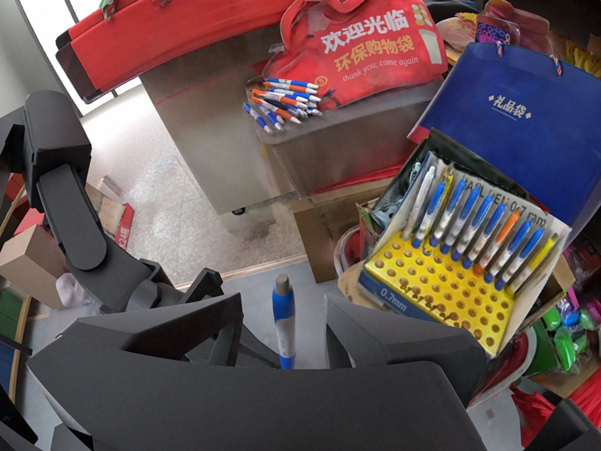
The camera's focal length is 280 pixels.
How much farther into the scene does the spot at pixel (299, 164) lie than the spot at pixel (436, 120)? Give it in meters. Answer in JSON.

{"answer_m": 0.094}

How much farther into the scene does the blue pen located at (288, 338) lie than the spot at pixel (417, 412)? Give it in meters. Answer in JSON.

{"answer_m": 0.105}

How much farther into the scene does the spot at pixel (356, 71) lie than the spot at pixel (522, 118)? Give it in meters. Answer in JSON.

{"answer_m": 0.131}

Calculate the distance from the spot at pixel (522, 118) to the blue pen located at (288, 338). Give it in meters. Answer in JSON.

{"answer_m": 0.354}

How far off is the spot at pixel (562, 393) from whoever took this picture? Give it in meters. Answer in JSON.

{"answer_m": 0.273}

